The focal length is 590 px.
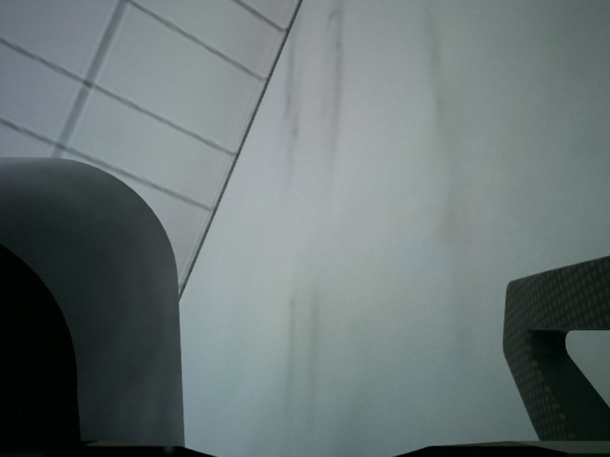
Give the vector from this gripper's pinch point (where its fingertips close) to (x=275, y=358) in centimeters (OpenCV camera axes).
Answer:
(-1.0, 6.6, 26.4)

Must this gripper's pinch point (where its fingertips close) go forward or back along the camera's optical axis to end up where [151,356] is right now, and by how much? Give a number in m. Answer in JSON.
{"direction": "back", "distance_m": 0.083}

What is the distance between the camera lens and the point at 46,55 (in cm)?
46.5

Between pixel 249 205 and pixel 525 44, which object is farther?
pixel 249 205

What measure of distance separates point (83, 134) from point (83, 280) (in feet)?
1.67

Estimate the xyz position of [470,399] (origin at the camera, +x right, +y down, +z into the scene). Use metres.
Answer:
(0.071, 0.073, 0.250)

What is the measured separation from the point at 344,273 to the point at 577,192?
14.3 centimetres

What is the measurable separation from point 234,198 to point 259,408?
19.2cm

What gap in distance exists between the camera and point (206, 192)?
1.819 feet

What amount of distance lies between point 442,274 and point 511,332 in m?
0.18

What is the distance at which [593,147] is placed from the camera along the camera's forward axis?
9.65 inches

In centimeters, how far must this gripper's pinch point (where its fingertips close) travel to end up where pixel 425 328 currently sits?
19.1

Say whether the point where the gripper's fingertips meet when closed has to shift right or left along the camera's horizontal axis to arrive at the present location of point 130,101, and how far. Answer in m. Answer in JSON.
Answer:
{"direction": "left", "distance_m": 0.142}

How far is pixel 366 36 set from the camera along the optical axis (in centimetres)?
41.9

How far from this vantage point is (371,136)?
1.222ft

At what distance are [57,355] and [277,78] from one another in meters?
0.50

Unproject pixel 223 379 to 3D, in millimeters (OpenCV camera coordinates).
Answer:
(-57, 106, 411)

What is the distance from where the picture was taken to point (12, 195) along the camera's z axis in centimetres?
1.9

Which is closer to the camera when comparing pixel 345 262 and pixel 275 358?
pixel 345 262

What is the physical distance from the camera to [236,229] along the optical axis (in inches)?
18.70

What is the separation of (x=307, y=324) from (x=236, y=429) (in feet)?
0.29

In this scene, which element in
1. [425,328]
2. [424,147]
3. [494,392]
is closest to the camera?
[494,392]

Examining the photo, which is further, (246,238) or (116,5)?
(116,5)

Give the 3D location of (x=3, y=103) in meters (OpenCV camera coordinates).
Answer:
(-0.234, -0.097, 0.455)

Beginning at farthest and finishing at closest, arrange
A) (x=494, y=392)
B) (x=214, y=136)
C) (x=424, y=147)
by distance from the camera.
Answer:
(x=214, y=136), (x=424, y=147), (x=494, y=392)

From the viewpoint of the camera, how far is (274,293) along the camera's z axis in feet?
1.31

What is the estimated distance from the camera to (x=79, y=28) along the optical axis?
1.557 ft
